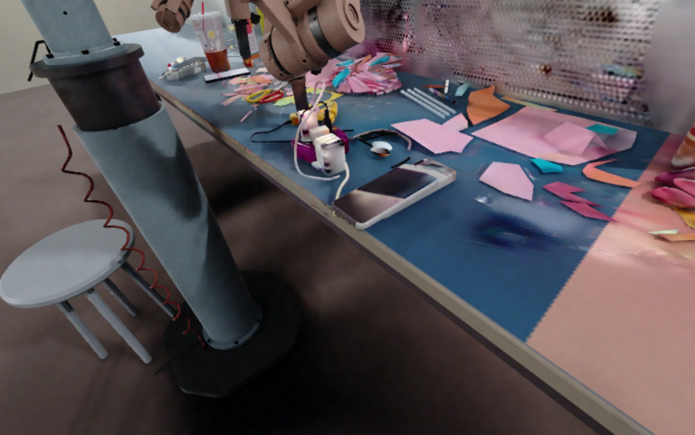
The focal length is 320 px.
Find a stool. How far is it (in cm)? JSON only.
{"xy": [82, 246], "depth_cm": 95.7}
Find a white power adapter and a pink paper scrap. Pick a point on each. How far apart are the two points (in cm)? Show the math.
White power adapter: pixel (331, 166), depth ~ 56.6 cm
Pink paper scrap: pixel (505, 179), depth ~ 52.3 cm
Offset in the image plane ~ 28.5 cm
Depth offset = 56.6 - 52.3 = 4.3 cm
Straight-line distance = sqrt(offset in the image plane**2 + depth offset**2) = sqrt(28.5**2 + 4.3**2) = 28.8 cm
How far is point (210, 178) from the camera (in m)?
2.06
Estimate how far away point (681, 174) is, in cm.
46.4
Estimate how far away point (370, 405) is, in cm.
96.0
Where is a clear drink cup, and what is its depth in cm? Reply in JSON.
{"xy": [208, 40], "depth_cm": 112.9}
